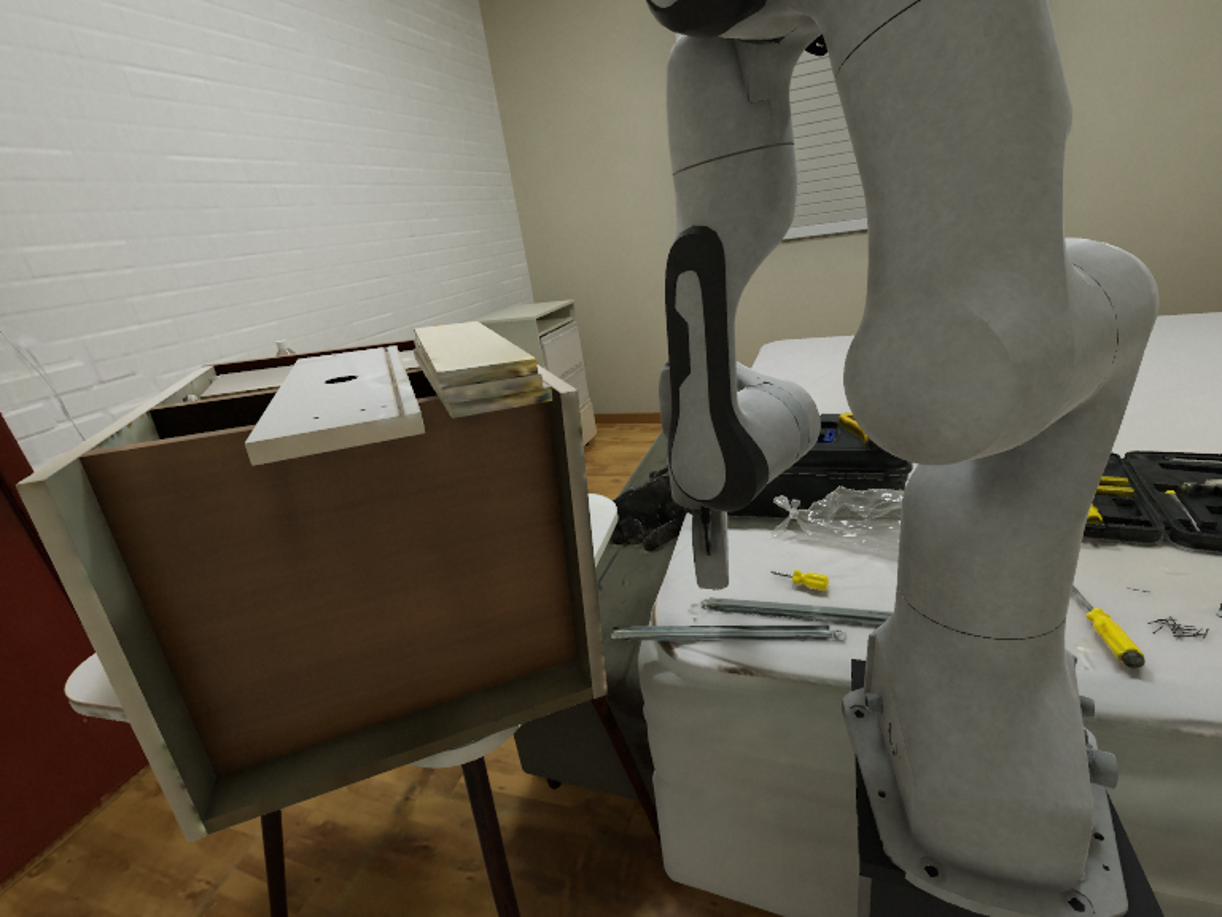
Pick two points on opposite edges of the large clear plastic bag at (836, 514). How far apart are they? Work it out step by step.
Real size ≈ 9.2 cm
Edges: (834, 542), (839, 487)
Size in pixels = √((839 - 834)² + (542 - 487)²) = 55 px
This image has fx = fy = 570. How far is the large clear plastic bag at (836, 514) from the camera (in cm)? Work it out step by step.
Depth = focal length · real size / size in pixels = 570 · 9.2 / 55 = 95.3 cm
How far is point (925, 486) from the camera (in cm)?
41.6
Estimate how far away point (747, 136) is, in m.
0.469
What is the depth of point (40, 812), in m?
1.355
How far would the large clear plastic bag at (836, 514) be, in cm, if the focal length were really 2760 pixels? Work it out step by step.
Depth = focal length · real size / size in pixels = 2760 · 9.2 / 55 = 461.7 cm
